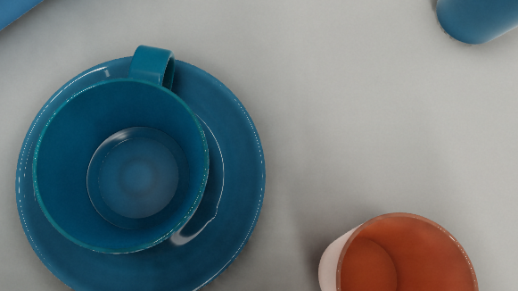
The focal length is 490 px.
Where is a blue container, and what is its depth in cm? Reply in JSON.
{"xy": [156, 170], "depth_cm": 20.1}
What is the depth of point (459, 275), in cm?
15.0
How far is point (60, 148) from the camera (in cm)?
17.9
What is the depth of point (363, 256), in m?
0.194
